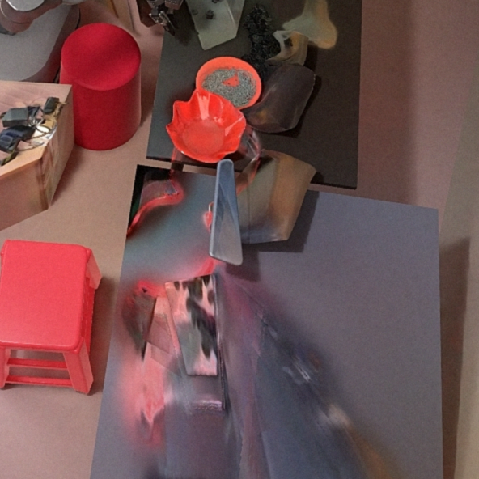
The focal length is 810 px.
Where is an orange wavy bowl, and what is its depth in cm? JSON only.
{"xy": [193, 125], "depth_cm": 239.0}
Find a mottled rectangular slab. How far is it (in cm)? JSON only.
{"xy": [201, 362], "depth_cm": 211.5}
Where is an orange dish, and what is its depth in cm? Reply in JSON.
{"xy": [209, 68], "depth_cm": 245.8}
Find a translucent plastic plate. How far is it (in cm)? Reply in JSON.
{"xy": [221, 28], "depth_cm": 253.4}
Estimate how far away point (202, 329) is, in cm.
215.1
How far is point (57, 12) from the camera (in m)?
2.953
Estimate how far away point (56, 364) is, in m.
2.499
